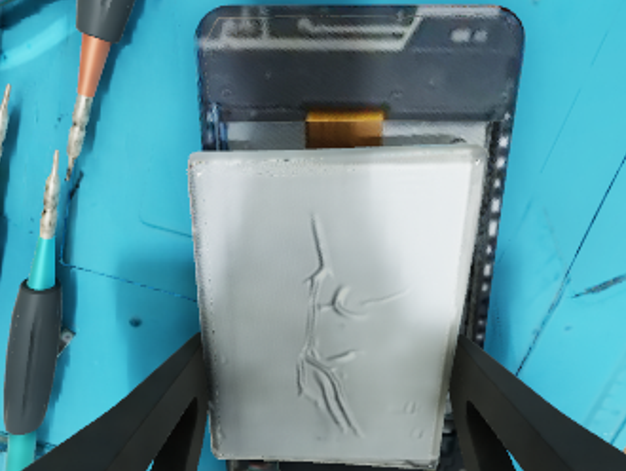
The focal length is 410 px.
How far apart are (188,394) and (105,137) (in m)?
0.066

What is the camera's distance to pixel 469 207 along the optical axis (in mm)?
86

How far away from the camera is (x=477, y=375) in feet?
0.294

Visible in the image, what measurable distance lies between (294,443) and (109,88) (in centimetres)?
10.2

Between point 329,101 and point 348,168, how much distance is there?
20mm

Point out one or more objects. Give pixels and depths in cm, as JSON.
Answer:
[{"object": "silver phone battery", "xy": [367, 263], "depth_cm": 9.1}]

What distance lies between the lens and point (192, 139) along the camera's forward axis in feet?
0.337

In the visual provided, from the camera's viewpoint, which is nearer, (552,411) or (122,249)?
(552,411)

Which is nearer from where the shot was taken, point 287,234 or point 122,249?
point 287,234

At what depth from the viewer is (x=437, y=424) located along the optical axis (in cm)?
11.0

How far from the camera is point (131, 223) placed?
0.368 feet

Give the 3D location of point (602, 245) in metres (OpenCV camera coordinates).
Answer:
(0.078, 0.002, 0.113)

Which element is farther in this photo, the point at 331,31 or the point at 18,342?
the point at 18,342

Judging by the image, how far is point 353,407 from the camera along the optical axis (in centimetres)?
10.7

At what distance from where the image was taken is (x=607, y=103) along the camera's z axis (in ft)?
0.327

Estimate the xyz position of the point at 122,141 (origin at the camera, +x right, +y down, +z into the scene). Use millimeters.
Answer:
(-50, -25, 104)

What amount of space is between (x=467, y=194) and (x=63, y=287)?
0.112m

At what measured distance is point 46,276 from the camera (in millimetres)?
105
